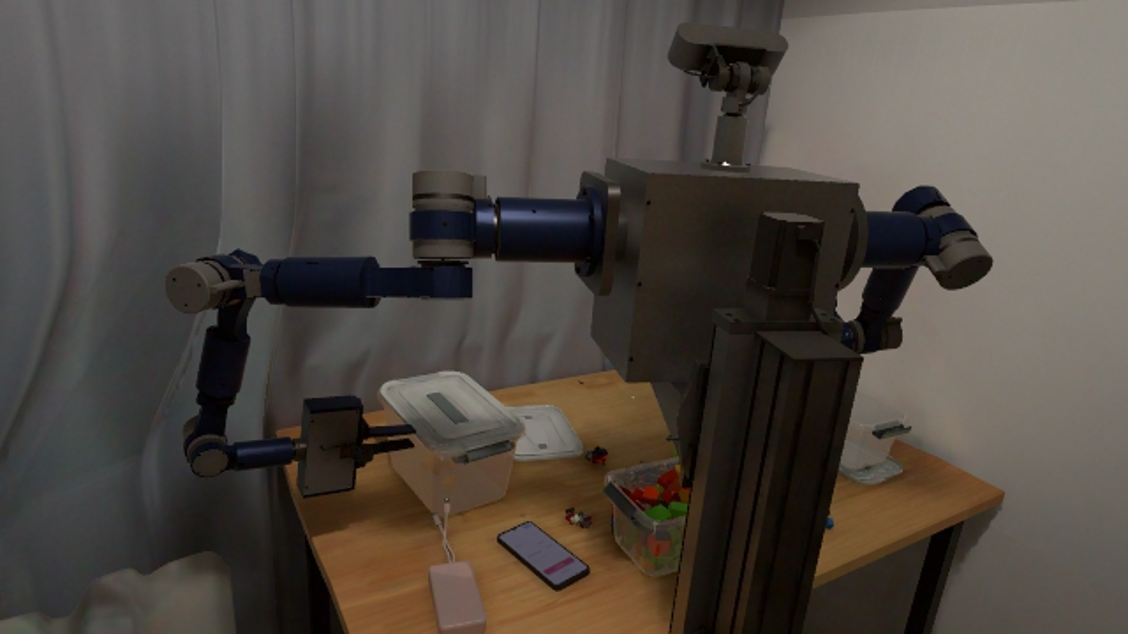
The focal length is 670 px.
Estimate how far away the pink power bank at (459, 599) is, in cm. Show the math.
True span: about 7.3 cm
Endpoints: (432, 604), (481, 595)
Apparent span = sqrt((481 - 432)^2 + (604 - 595)^2) = 50 px
Depth = focal length * true span / apparent span = 670 * 7.3 / 50 = 97.8 cm
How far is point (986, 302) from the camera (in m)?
1.487
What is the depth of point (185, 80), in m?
1.101
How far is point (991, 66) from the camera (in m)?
1.417
